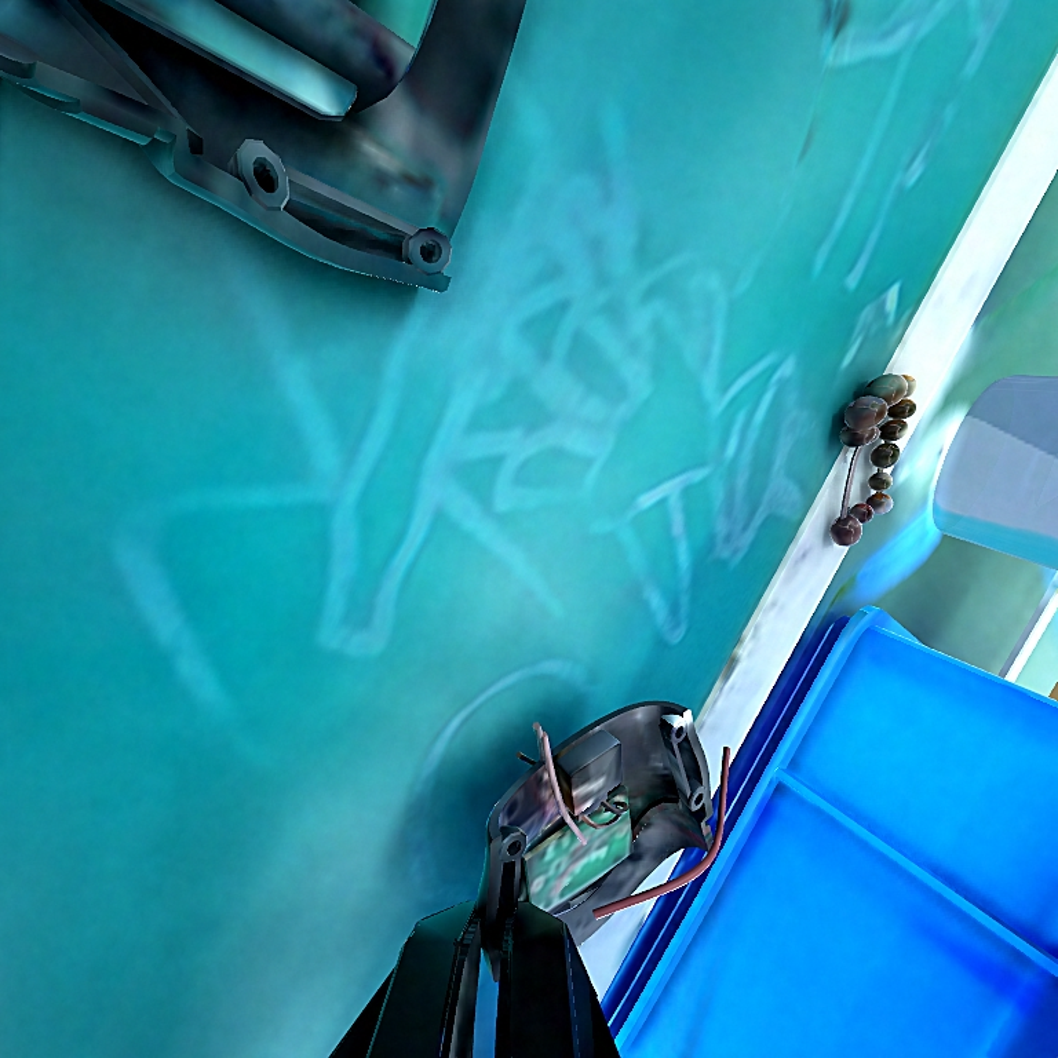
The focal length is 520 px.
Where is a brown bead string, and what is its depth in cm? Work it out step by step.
Position in the image: (893, 398)
Edge pixels: (847, 546), (889, 373)
Size in the image = √((889 - 847)² + (546 - 373)²) = 178 px
Real size ≈ 5.1 cm
Distance from the camera = focal length · real size / size in the image = 520 · 5.1 / 178 = 14.9 cm
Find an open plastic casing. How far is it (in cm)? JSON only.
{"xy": [638, 813], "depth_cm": 11.9}
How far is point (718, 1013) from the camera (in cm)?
18.2
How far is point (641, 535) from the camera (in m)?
0.12
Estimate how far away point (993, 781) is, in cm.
15.2
